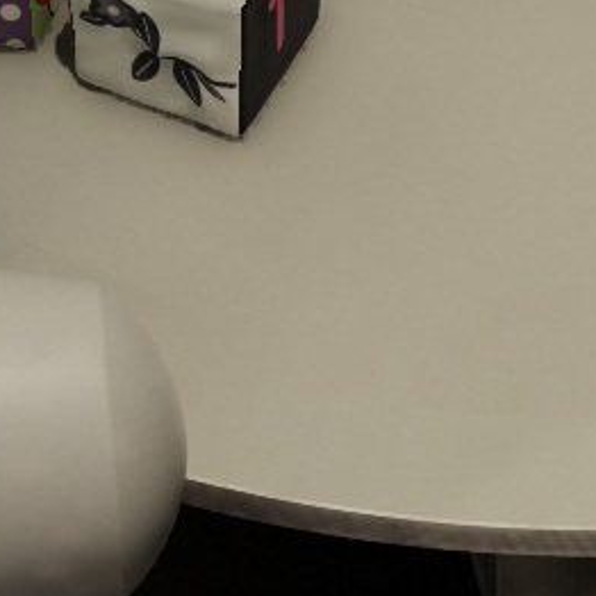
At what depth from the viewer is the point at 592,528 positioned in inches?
86.61

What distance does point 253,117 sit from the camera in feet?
7.64

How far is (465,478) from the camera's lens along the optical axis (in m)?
2.22

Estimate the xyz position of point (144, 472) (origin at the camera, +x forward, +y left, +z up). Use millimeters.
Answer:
(1656, 43, -49)

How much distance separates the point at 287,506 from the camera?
221.5cm

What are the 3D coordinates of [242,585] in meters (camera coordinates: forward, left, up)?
(3.109, 0.030, -0.153)

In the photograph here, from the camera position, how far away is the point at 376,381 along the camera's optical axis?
2.25m

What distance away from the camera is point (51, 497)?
164.3cm

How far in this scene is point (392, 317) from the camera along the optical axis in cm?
227.0

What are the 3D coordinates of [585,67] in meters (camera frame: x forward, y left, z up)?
(2.352, -0.116, 0.093)

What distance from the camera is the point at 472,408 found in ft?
7.35

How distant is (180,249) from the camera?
2.30 metres
